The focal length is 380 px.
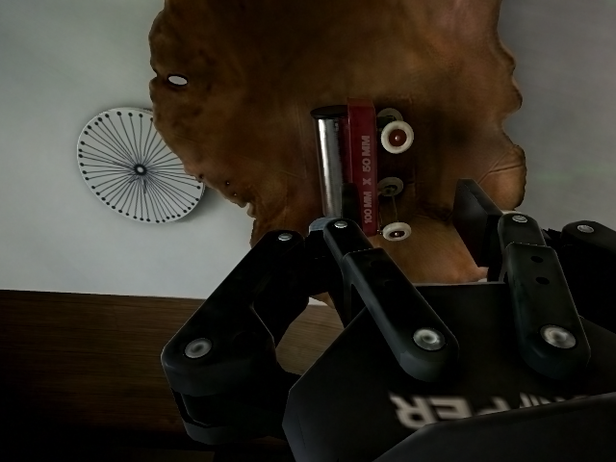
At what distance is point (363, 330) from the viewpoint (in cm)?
8.6

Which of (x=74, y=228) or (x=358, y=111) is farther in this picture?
(x=74, y=228)

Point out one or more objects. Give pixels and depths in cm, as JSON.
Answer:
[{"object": "red toy", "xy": [390, 127], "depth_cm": 24.0}]

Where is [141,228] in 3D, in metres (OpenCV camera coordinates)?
(-0.156, -0.002, 0.364)

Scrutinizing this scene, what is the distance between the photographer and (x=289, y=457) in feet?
0.258

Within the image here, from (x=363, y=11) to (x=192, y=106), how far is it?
127 mm

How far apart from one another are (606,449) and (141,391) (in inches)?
77.45

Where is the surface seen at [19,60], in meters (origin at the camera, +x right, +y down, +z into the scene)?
(-0.210, -0.125, 0.290)

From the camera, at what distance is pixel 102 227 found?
14.39 inches

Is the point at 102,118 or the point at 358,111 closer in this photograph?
the point at 358,111

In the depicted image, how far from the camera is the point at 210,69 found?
0.244m

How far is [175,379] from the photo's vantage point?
0.264 feet

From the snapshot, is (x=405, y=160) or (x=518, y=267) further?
(x=405, y=160)

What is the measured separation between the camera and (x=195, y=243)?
370 millimetres

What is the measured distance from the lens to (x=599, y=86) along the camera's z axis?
0.275 metres

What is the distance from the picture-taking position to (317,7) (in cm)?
23.4

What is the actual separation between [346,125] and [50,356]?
182.0 centimetres

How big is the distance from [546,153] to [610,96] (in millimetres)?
59
